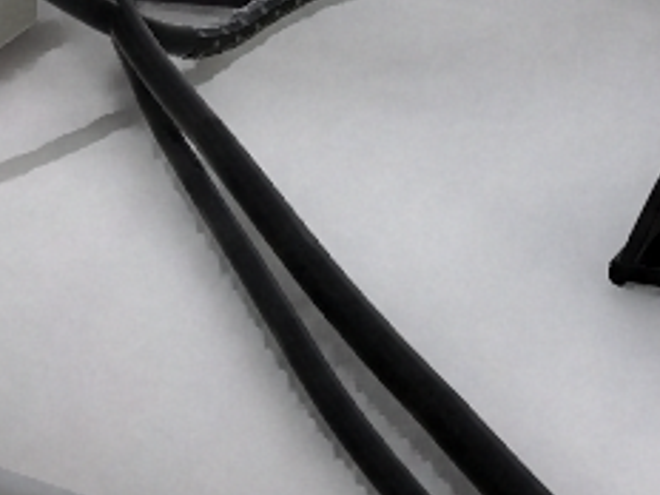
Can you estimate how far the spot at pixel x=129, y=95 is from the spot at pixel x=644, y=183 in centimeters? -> ~9.9 cm
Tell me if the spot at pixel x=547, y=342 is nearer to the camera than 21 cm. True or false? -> false
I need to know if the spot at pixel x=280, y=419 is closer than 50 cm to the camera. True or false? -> true
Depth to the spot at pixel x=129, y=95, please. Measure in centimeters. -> ~38.8 cm
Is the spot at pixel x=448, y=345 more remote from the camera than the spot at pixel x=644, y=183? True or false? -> false
